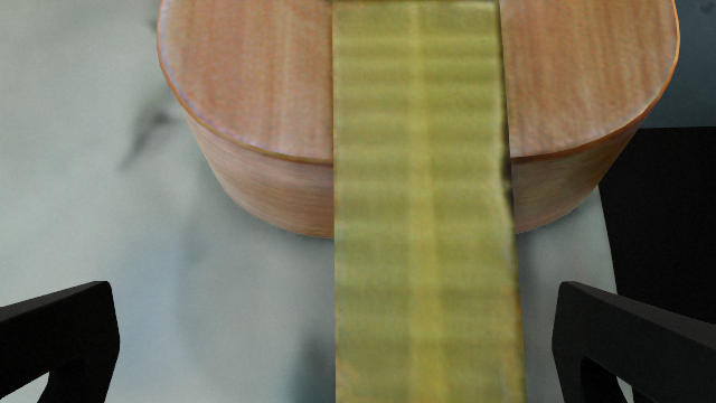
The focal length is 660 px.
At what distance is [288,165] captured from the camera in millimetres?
178

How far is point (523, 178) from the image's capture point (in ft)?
0.60

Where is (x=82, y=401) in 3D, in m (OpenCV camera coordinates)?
(-0.043, 0.031, 0.104)

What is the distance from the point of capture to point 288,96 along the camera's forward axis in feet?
0.60

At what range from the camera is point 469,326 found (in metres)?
0.15

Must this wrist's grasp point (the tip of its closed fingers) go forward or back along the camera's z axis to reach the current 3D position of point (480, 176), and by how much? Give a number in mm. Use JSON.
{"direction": "forward", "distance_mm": 48}

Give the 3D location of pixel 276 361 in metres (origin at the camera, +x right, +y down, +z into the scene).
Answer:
(-0.026, 0.052, 0.215)

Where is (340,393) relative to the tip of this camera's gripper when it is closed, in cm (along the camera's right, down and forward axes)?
(0.0, 2.2, 2.7)

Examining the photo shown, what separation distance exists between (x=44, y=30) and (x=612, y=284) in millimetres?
245

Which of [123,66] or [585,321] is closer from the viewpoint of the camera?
[585,321]

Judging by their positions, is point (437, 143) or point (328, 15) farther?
point (328, 15)

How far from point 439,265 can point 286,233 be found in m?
0.09

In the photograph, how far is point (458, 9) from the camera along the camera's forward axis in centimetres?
18.7

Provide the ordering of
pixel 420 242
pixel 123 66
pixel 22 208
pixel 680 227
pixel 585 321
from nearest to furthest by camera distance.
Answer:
pixel 585 321 → pixel 420 242 → pixel 22 208 → pixel 123 66 → pixel 680 227

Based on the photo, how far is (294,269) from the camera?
0.23 m

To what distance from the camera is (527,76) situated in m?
0.18

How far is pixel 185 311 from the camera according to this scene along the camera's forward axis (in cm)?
22.3

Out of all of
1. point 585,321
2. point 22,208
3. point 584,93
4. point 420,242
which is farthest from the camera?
point 22,208

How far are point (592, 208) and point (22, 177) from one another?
0.21 m

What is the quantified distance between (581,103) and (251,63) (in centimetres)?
9.1

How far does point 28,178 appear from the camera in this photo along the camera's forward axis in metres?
0.25

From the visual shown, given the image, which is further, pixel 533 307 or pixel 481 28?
pixel 533 307

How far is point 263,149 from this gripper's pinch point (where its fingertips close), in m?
0.07

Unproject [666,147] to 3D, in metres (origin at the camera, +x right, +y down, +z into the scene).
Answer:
(0.402, -0.071, 0.863)

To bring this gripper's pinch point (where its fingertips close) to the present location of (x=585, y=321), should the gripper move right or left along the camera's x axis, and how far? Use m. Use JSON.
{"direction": "right", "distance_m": 0.039}

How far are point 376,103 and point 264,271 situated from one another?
0.08m

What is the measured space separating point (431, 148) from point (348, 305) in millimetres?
46
